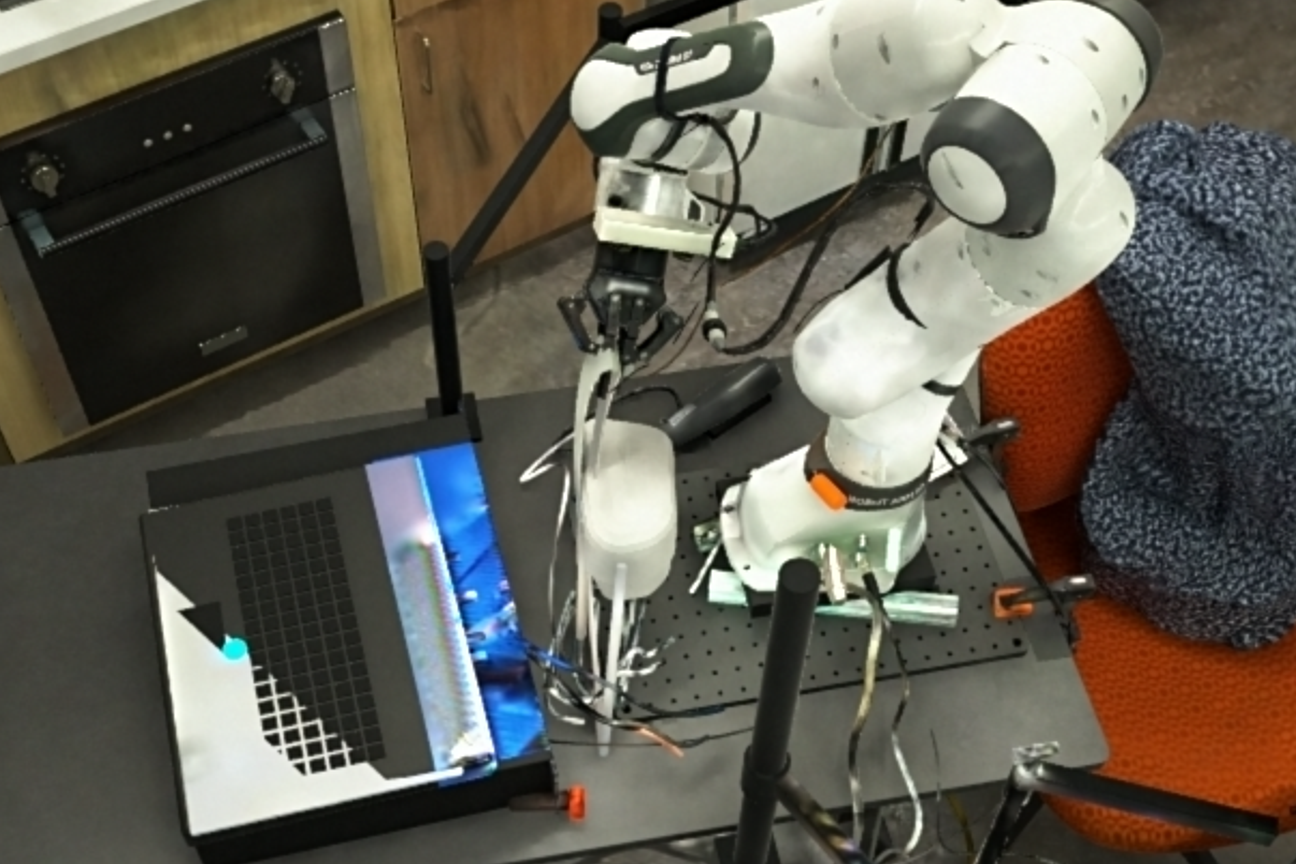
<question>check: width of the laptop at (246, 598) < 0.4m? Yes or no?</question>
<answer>yes</answer>
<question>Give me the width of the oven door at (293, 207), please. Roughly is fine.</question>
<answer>Edge to edge, the oven door at (293, 207) spans about 0.6m.</answer>
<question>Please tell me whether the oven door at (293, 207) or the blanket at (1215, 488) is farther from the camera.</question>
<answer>Between the oven door at (293, 207) and the blanket, the one lying at greater depth is the oven door.</answer>
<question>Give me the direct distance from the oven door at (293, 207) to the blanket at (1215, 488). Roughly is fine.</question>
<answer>The segment joining the oven door at (293, 207) and the blanket at (1215, 488) has a length of 1.4m.</answer>
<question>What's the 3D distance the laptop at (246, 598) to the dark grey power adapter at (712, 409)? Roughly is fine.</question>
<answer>The actual distance between the laptop at (246, 598) and the dark grey power adapter at (712, 409) is close to 0.6m.</answer>
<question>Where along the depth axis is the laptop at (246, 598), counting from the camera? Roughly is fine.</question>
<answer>The distance from the camera to the laptop at (246, 598) comes out to 1.7m.</answer>
